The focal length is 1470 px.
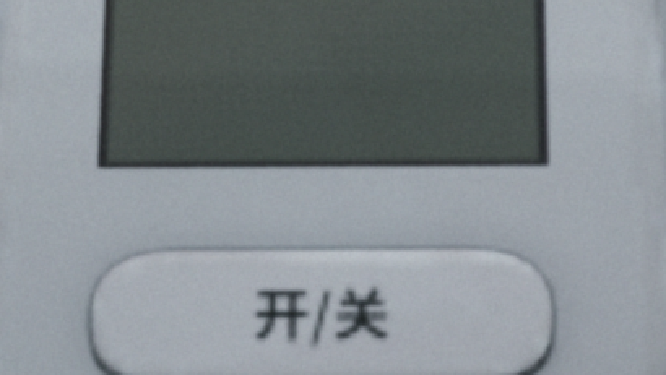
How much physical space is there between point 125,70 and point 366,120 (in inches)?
0.70

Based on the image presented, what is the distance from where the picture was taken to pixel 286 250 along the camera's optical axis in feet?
0.34

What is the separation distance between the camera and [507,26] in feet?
0.35

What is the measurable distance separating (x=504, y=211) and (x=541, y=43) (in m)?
0.01

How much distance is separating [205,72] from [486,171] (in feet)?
0.07

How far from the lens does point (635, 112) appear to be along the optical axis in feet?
0.34

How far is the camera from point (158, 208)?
0.10 m

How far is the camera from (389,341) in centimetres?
10.1

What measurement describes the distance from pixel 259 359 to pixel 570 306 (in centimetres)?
2.2

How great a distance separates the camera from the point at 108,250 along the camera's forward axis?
0.10 m

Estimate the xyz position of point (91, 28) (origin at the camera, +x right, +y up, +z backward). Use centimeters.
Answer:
(-1.8, 1.2, -10.9)

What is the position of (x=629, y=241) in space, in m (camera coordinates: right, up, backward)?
(0.021, -0.004, -0.103)

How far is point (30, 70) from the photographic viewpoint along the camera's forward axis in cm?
10.8

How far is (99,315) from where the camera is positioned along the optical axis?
0.336 feet

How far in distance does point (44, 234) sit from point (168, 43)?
0.02 meters

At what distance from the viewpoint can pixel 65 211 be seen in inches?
4.15

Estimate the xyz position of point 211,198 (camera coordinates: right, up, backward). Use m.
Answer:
(-0.009, -0.001, -0.105)
